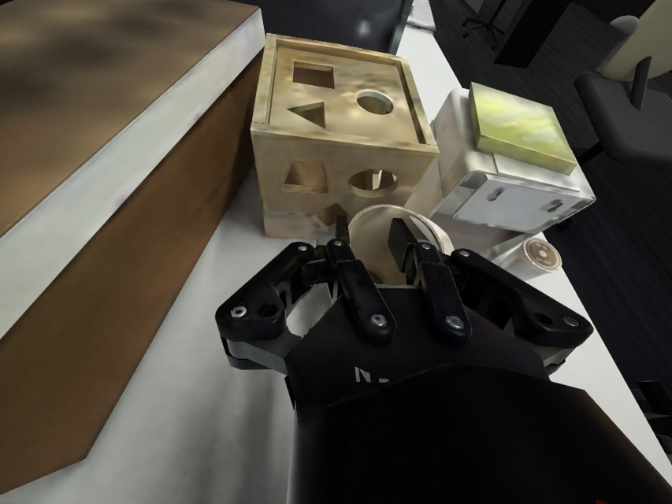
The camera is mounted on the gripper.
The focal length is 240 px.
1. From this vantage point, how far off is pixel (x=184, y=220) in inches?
8.3
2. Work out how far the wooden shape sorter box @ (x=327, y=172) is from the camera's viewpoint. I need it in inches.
7.7
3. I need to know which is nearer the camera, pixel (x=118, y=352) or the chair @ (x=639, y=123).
pixel (x=118, y=352)
